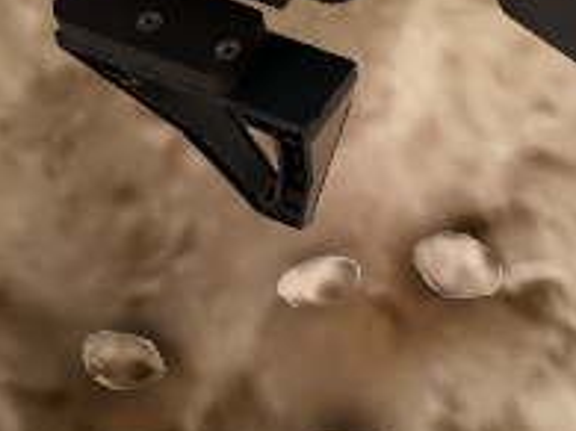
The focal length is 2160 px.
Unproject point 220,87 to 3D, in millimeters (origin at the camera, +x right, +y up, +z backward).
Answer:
(-14, 27, -455)

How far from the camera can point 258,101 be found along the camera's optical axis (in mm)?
453

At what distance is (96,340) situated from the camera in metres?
0.611

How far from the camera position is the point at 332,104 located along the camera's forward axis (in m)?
0.453

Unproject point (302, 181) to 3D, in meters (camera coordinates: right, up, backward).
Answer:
(0.003, 0.008, -0.511)

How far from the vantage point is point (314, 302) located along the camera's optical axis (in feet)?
1.968

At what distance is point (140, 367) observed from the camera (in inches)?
23.85

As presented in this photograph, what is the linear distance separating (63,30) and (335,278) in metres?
0.151

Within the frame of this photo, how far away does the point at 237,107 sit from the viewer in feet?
1.496

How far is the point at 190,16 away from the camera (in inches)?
18.24

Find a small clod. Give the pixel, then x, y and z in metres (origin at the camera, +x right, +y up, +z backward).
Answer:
(459, 278), at (0.048, -0.018, -0.602)

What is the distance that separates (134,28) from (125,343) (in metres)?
0.163

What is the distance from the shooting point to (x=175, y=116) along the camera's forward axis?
19.53 inches
